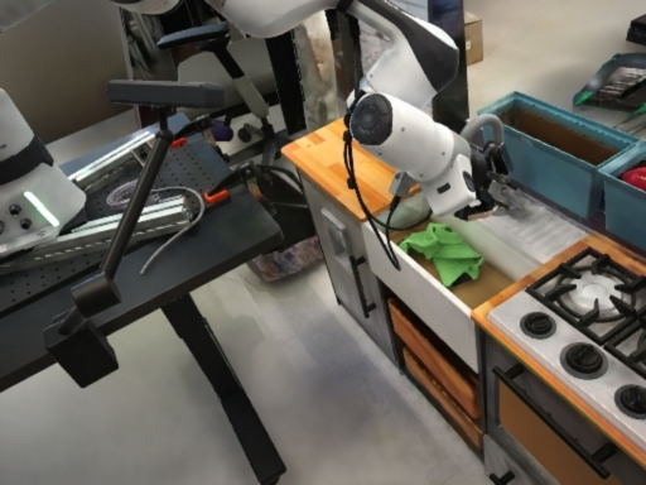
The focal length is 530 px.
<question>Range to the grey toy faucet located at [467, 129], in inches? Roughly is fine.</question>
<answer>~34 inches.</answer>
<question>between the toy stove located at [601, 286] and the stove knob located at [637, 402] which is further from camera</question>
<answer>The toy stove.</answer>
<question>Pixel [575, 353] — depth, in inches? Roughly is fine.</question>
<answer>~29 inches.</answer>
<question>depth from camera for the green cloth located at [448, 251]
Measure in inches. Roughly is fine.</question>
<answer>~42 inches.</answer>
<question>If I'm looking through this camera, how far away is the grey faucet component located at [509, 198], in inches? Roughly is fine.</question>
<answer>~37 inches.</answer>
